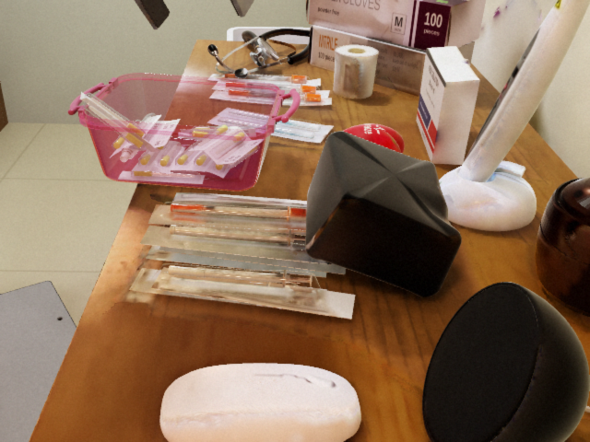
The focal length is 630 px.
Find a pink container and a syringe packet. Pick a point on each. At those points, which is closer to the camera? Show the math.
Pink container: at (154, 144), depth ≈ 58.2 cm
Syringe packet: at (270, 291), depth ≈ 45.9 cm
Comparison: 45.9 < 58.2
Closer: syringe packet
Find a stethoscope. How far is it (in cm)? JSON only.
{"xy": [262, 52], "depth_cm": 91.9}
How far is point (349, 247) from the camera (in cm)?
44.4
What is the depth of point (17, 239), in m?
2.128
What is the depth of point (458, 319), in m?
0.389
